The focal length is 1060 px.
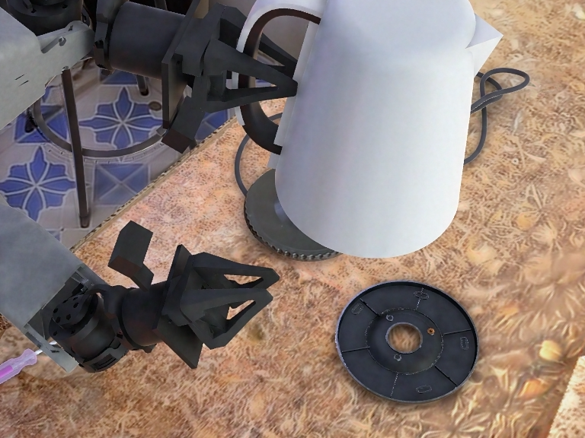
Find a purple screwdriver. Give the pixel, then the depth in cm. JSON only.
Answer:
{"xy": [9, 372], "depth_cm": 116.5}

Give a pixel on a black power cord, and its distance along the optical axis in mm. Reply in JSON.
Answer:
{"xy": [490, 97], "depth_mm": 1416}

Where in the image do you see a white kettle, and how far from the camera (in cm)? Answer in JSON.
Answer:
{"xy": [384, 82], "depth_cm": 76.3}

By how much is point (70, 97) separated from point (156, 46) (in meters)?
1.54

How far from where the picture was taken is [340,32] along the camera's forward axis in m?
0.77

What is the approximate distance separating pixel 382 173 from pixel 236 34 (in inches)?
6.66

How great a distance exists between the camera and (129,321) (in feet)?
3.31

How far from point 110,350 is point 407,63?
1.516 ft

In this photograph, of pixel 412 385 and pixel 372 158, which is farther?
pixel 412 385

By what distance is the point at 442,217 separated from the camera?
89.6 cm

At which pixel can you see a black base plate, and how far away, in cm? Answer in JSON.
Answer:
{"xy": [400, 383], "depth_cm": 118.2}

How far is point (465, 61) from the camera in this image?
0.78m

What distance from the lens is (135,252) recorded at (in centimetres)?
94.6

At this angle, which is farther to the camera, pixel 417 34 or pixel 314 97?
pixel 314 97

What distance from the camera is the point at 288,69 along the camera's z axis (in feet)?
2.88

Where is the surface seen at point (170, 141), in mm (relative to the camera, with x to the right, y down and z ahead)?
(-108, -68, 938)

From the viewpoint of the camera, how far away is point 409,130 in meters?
0.79

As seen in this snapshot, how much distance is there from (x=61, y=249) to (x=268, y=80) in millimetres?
335

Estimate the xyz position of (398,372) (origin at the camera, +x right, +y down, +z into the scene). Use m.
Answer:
(0.119, 0.173, 1.188)

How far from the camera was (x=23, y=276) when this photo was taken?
1056 mm

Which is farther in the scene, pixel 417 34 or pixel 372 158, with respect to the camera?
pixel 372 158
